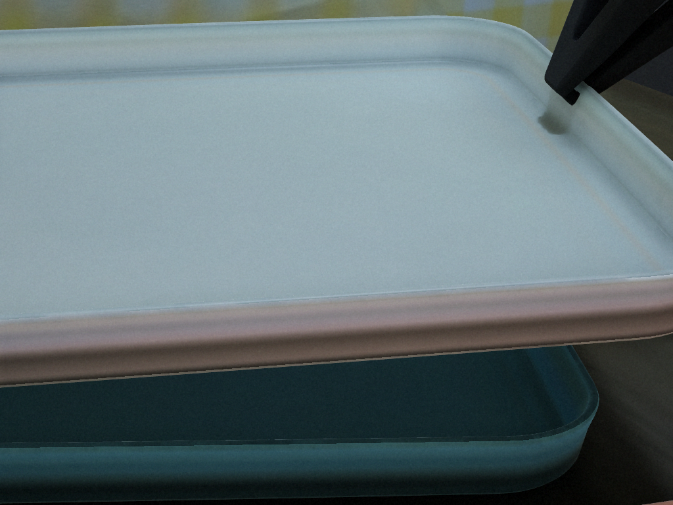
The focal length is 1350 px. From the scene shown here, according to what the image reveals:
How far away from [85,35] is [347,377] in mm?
157

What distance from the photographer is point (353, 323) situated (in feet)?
0.866

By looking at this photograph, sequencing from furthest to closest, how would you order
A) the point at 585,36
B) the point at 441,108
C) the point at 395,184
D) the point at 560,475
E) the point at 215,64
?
the point at 215,64, the point at 441,108, the point at 585,36, the point at 395,184, the point at 560,475

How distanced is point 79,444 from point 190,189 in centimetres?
8.4

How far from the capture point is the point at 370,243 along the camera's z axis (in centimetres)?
32.2

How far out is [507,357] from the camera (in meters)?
0.386

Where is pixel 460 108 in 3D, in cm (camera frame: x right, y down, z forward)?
(3.8, -4.5, 41.8)

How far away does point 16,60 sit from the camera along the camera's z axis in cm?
44.4

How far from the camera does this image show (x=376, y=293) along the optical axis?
261 mm

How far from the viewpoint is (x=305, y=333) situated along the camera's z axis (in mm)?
264

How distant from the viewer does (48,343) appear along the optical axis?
0.838 feet

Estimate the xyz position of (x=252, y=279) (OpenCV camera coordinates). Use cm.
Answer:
(-1.9, 0.6, 30.3)

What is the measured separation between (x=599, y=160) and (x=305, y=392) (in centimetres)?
10.3

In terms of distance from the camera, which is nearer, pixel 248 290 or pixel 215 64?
pixel 248 290

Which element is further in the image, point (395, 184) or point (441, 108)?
point (441, 108)

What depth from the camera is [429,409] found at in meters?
0.354

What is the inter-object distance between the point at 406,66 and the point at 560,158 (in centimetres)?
10.1

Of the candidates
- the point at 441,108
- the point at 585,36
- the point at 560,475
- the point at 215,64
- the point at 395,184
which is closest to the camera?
the point at 560,475

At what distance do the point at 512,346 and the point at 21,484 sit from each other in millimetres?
115

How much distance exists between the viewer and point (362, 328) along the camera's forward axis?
26.5 centimetres

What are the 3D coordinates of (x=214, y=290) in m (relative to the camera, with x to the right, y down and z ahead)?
(-0.027, 0.009, 0.298)

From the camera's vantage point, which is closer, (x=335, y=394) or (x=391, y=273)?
(x=391, y=273)

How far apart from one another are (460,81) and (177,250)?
15.9 centimetres
